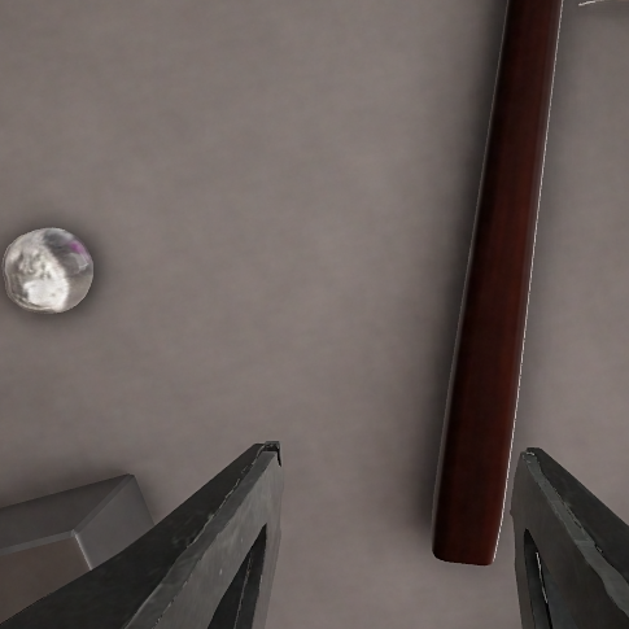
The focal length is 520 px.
The distance between the camera and the hammer at (496,230) comes out to one hundred thirty-eight millimetres.
The point at (509,126) has a depth from the camera of one hundred thirty-two millimetres.
Comparing the point at (471,378) and the point at (33,232), the smaller distance from the camera belongs to the point at (471,378).
The nearer to the camera, of the point at (550,17) and the point at (44,271), is the point at (550,17).
The range from the camera to the point at (212,577) is sixty-six millimetres.
The actual distance between the point at (44,271) and the hammer at (496,230) is close to one hundred thirty-seven millimetres.
The picture puts the point at (269,592) at a depth of ninety-four millimetres.
